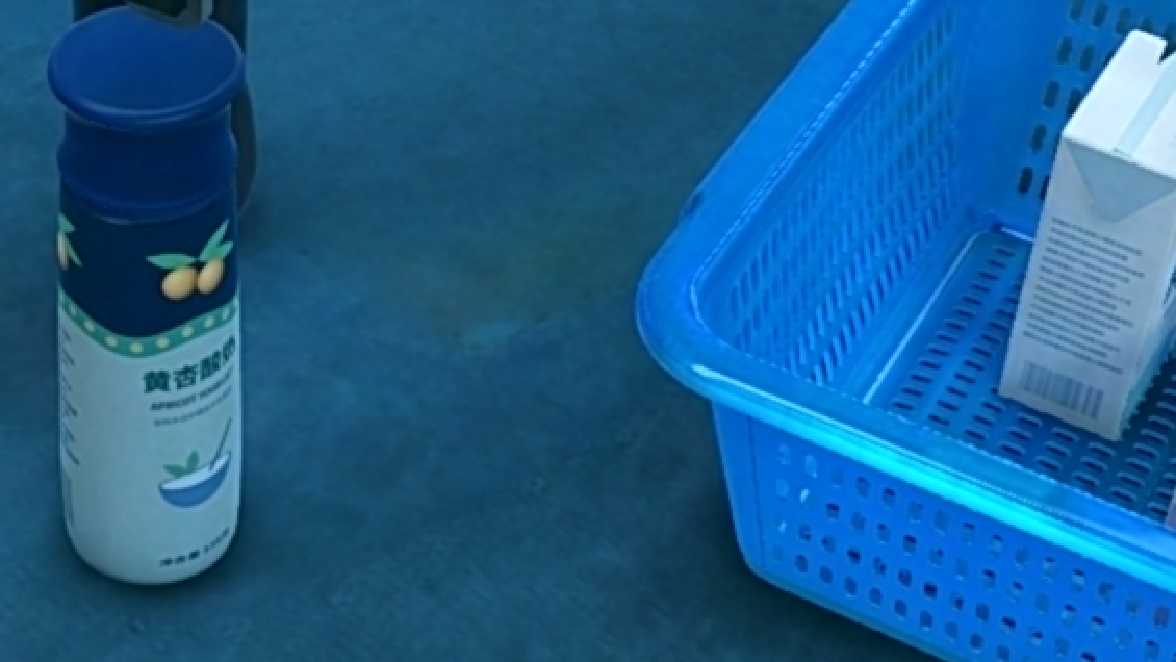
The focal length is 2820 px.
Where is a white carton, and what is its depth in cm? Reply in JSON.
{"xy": [1162, 171], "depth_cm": 81.1}
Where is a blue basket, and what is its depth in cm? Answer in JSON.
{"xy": [798, 448], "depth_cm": 76.3}
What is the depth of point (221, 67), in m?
0.716
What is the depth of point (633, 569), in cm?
82.8
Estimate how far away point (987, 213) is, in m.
0.954
